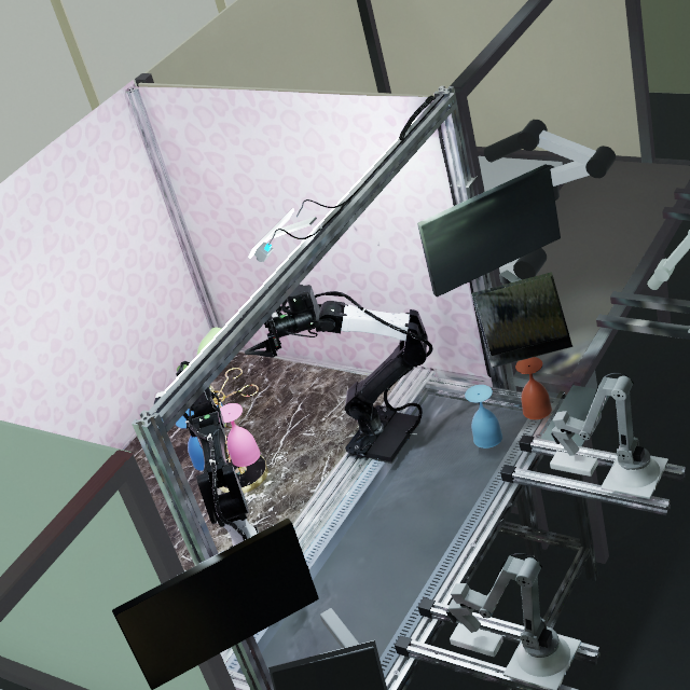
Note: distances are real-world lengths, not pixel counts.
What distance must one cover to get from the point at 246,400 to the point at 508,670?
55.84 inches

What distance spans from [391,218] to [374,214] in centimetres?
5.7

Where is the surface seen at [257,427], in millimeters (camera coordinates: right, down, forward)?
(-267, 250, 3837)

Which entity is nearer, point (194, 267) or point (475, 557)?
point (475, 557)

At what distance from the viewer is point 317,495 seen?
11.598 ft

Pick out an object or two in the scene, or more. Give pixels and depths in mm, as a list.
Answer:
- orange-red wine glass [533,394]: 3534 mm
- pink wine glass [242,446]: 3448 mm
- pale blue wine glass [485,421]: 3486 mm

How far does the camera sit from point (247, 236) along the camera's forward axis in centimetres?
393.1

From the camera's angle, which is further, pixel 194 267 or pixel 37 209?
pixel 194 267

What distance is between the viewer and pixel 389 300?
12.438 feet

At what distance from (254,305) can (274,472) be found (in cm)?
110.3

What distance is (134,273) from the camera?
12.798ft

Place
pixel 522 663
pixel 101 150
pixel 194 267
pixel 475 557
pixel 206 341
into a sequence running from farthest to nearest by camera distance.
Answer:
pixel 194 267
pixel 101 150
pixel 206 341
pixel 475 557
pixel 522 663

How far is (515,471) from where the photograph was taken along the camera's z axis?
338.9 cm

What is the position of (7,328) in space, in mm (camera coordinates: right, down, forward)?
(-937, -46, 3506)

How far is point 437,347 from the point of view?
149.83 inches

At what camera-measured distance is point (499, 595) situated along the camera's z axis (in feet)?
9.04

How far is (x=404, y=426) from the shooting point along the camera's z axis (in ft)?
11.99

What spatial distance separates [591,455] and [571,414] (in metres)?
0.22
